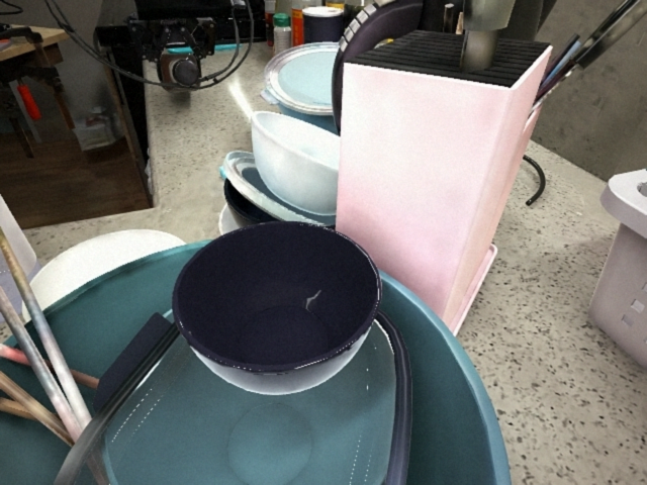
Between the light blue bowl at (306, 170) and the spot at pixel (197, 71), how far is it (millimeters)? Tell me briefly.
~417 millimetres
Tell me the distance between the camera and the light blue bowl at (306, 170). Report lengths in millimeters. Tell me briefly.
About 338 millimetres.
Range to the spot at pixel (526, 271) (millimeters)? Tell me briefly.
Its depth is about 426 millimetres.
Give the depth of the spot at pixel (515, 474) relative to the camera. Report lengths in millimeters. Tell me briefly.
It's roughly 270 millimetres from the lens.
What is the distance between the camera and the spot at pixel (365, 101) (millimeters)? Tell me briefly.
Its depth is about 215 millimetres.
How far apart are the spot at pixel (399, 144) and the spot at pixel (526, 271) in real space, point to point (millimeters)? Tell me briefly.
Somewhere around 286 millimetres.
How far back from the lens is the spot at pixel (399, 144) (millimeters)? Tell me briefly.
Estimated at 216 millimetres.
